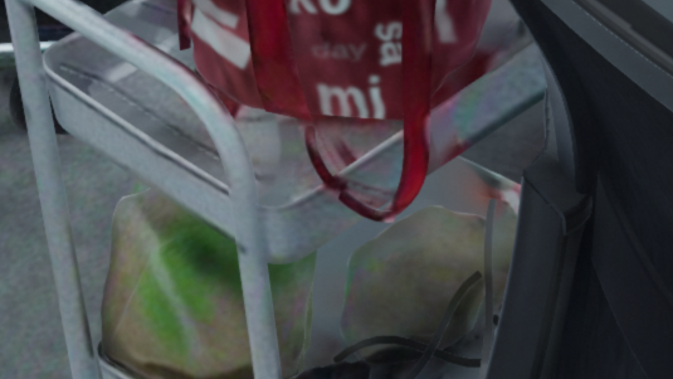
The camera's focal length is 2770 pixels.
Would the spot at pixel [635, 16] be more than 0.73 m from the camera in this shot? yes
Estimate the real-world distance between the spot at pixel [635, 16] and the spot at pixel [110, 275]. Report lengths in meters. 1.25
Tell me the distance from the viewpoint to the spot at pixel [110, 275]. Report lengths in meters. 2.16
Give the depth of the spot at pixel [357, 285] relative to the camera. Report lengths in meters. 2.16
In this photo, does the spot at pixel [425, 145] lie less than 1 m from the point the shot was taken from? no
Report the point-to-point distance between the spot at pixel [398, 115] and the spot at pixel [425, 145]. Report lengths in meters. 0.11
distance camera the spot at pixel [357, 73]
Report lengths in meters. 1.96
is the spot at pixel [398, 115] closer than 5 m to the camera yes
